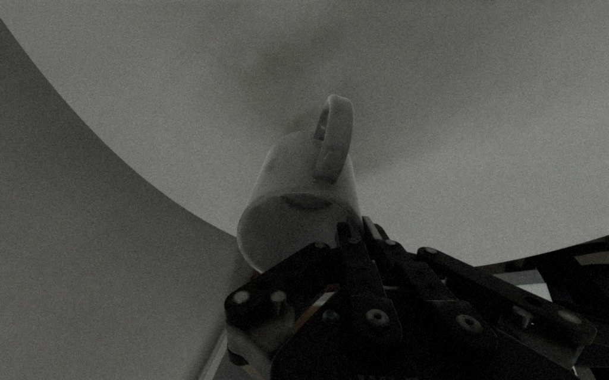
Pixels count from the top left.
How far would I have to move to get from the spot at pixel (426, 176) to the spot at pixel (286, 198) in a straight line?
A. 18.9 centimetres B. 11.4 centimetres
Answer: A
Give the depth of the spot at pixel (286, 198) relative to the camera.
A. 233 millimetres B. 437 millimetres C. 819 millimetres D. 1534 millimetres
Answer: A
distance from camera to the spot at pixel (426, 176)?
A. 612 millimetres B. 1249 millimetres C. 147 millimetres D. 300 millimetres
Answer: D
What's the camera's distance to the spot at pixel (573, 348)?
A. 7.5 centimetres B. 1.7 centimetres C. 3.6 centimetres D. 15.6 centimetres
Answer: A
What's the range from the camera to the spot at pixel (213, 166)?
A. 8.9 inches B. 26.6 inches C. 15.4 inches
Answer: C
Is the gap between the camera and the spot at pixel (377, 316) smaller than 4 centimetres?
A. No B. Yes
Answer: A
